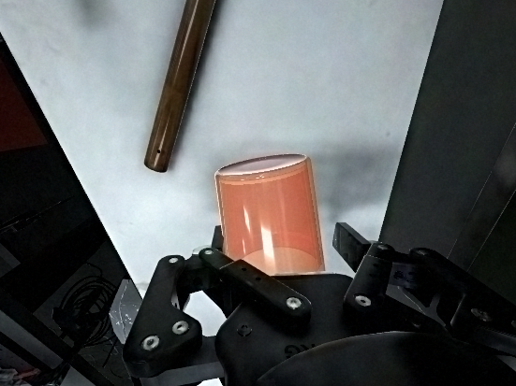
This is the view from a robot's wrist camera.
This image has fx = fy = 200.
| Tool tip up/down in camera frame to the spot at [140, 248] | down |
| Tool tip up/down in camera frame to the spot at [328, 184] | up |
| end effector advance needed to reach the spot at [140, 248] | 1.0 cm |
